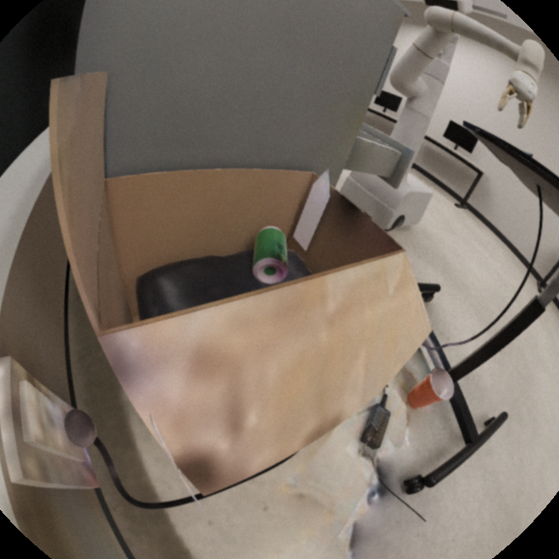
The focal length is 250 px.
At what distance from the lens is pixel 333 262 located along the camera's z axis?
524 mm

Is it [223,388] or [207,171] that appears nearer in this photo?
[223,388]

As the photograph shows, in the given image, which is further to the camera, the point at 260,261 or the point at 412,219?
the point at 412,219

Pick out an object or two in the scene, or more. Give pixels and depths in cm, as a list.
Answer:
- power adapter [373,441]: 45.4 cm
- brown cardboard box [227,403]: 18.4 cm
- black table [475,441]: 42.4 cm
- green can [273,238]: 47.7 cm

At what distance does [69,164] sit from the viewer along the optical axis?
3.53 inches

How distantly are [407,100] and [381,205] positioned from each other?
1.899ft

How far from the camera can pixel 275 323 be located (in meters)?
0.222

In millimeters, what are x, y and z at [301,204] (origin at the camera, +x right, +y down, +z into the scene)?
(54, -179, 571)

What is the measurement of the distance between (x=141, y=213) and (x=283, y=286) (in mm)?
298

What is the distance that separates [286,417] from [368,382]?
114mm

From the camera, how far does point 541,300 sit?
33.1 cm

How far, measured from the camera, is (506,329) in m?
0.413

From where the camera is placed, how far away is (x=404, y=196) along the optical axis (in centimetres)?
107.4

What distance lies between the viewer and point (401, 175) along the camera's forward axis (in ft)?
2.362

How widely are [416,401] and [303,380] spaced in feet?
1.743

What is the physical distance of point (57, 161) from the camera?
0.226ft

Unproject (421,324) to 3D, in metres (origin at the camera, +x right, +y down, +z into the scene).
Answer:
(0.225, 0.072, 0.344)

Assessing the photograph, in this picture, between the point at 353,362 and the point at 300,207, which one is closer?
the point at 353,362
